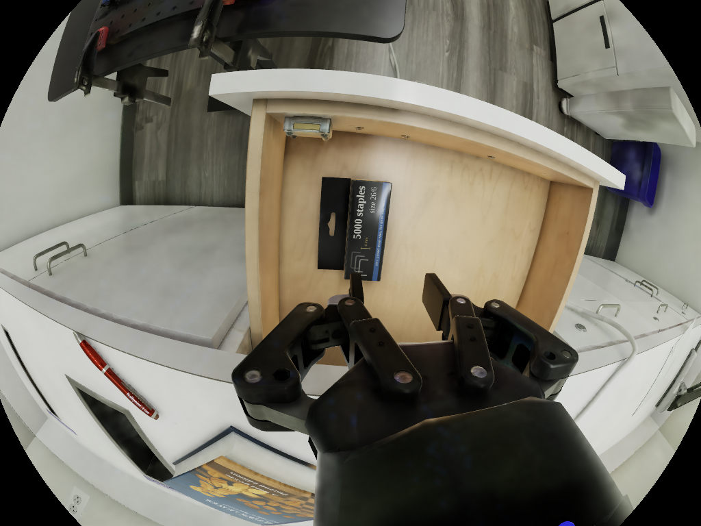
[request] What's the z-distance of the drawer located at 638,307 from the camera? Answer in a sentence.
[reply] The distance from the camera to the drawer located at 638,307 comes out to 0.393 m.
[request] What's the z-distance of the red pen located at 141,406 from the camera? Answer in a sentence.
[reply] The distance from the camera to the red pen located at 141,406 comes out to 0.185 m.
[request] What's the z-distance of the blue book located at 225,473 from the camera? Answer in a sentence.
[reply] The distance from the camera to the blue book located at 225,473 comes out to 0.174 m.
[request] What's the z-distance of the black box located at 363,252 from the camera? Answer in a sentence.
[reply] The distance from the camera to the black box located at 363,252 comes out to 0.276 m.
[request] What's the z-distance of the surface at 608,237 from the camera? Answer in a sentence.
[reply] The distance from the camera to the surface at 608,237 comes out to 1.057 m.
[request] What's the z-distance of the surface at 359,228 from the camera? Answer in a sentence.
[reply] The distance from the camera to the surface at 359,228 comes out to 0.266 m.
